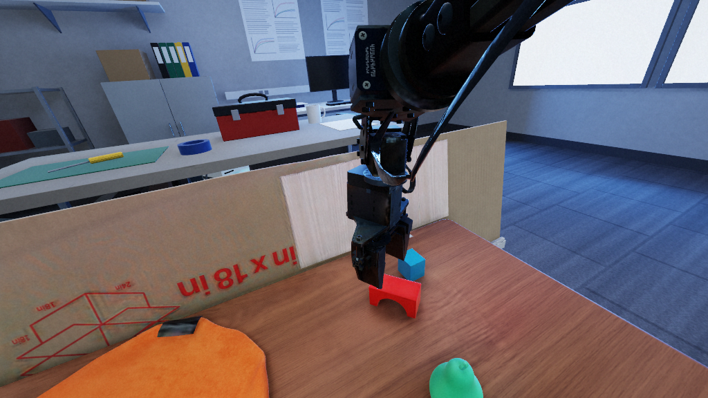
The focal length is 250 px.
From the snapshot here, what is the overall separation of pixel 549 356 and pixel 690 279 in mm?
1665

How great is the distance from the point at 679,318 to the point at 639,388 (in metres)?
1.34

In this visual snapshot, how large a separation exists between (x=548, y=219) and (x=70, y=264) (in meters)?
2.16

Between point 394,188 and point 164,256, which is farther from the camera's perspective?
point 164,256

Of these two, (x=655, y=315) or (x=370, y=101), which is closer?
(x=370, y=101)

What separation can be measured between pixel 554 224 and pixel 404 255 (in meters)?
1.86

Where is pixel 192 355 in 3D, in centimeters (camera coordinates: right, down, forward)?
(-17.6, 17.1, 26.9)

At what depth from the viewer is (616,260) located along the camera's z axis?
1298 millimetres

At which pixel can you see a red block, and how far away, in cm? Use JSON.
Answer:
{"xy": [406, 294], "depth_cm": 28.8}

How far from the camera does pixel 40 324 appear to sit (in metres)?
0.26

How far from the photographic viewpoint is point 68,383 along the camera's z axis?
0.827 ft

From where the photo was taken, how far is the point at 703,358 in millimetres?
854

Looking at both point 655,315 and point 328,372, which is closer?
point 328,372

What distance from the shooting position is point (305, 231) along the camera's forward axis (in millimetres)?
367

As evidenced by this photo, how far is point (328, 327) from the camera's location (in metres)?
0.29

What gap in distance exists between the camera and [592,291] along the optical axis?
1.14m

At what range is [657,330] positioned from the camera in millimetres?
951

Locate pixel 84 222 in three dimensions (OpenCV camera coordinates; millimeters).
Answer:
(-281, 25, 258)
